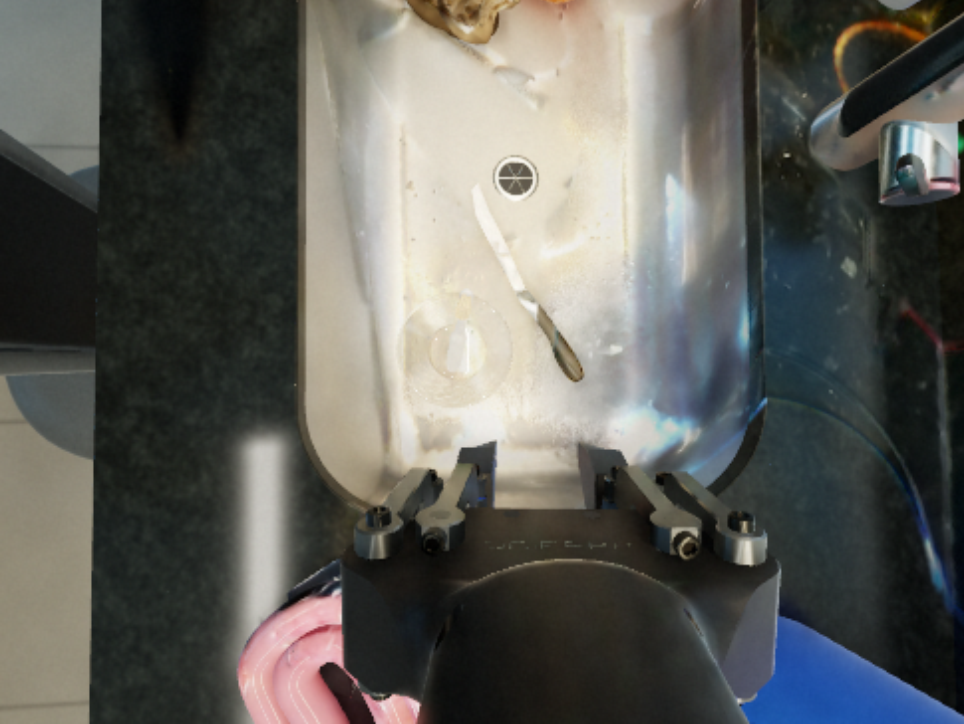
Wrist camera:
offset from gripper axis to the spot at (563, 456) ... 3.8cm right / 9.1cm down
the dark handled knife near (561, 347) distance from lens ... 52.4cm
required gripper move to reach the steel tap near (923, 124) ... 23.6cm right / 16.5cm up / 11.3cm forward
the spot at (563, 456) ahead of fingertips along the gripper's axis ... 27.3cm
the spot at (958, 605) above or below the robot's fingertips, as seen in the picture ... below
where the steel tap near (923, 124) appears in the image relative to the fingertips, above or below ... above
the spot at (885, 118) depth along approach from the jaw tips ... 12.9cm
